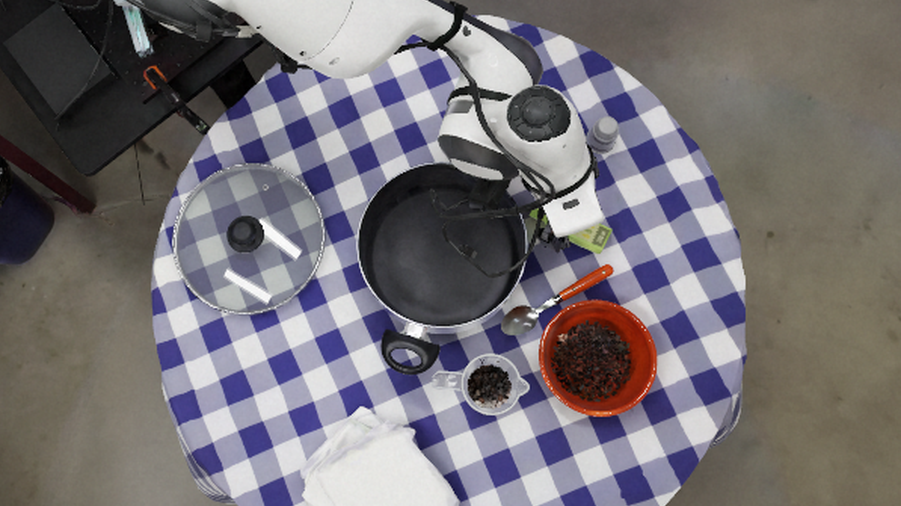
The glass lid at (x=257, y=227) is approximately 0.25 metres in width.
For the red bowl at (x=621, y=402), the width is 0.16 metres.
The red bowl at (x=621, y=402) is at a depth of 1.22 metres.
